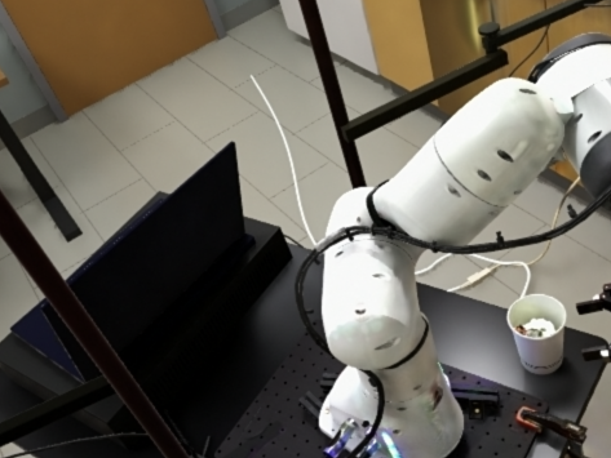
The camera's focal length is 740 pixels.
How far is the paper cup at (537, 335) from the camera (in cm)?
119.9
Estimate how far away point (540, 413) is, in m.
1.094
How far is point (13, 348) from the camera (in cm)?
138.7
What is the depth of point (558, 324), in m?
1.174
